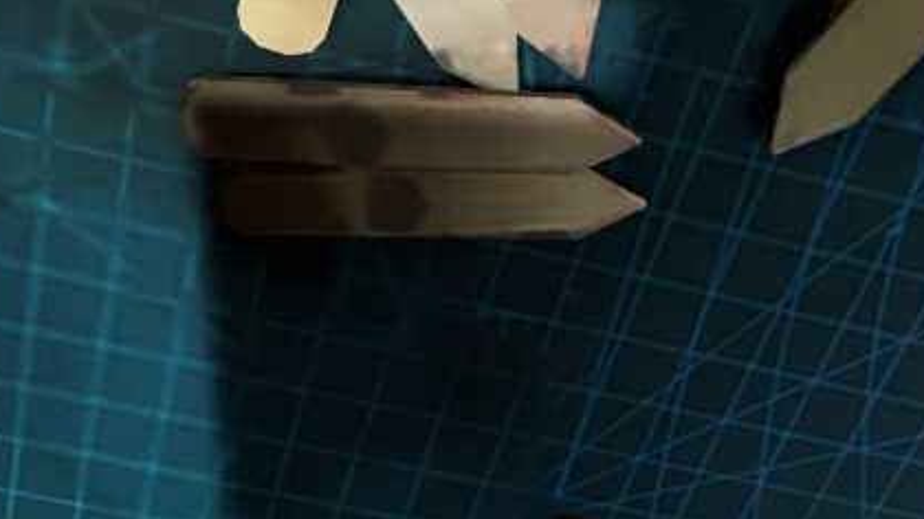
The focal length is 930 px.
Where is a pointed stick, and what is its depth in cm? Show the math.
Position in the image: (368, 190)
Endpoints: (213, 196), (644, 206)
Apparent size = sqrt((644 - 213)**2 + (206 - 196)**2) = 431 px
Real size ~ 5.8 cm
Depth = focal length * real size / apparent size = 930 * 5.8 / 431 = 12.5 cm
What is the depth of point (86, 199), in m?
0.12
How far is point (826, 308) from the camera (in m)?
0.13
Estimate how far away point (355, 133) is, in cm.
11.9
